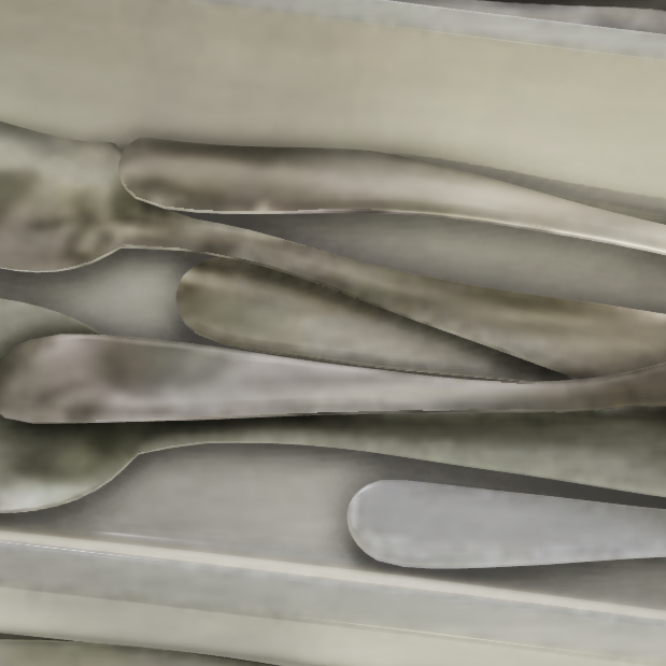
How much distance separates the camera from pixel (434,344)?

17.2 cm

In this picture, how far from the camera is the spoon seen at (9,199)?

18.1 cm

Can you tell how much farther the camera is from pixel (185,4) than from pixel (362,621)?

3.1 cm

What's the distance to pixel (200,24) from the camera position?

15.4 cm

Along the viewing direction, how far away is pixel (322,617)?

12.0 cm

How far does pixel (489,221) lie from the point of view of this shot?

17.0 cm

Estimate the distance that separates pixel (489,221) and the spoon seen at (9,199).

9.0 cm

